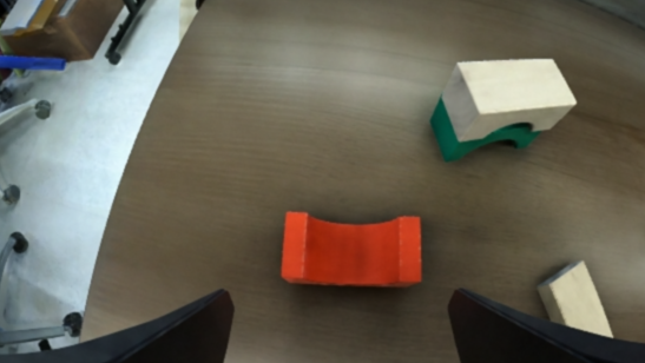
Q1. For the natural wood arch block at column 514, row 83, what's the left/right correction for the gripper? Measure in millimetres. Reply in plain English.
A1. My estimate is 82mm right.

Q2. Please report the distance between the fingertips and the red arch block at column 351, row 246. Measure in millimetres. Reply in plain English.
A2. Looks like 57mm.

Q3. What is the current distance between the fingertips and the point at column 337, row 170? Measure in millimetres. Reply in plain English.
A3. I estimate 95mm.

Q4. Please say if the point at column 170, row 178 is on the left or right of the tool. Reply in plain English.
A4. I'm going with left.

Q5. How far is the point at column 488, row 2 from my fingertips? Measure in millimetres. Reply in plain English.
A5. The gap is 275mm.

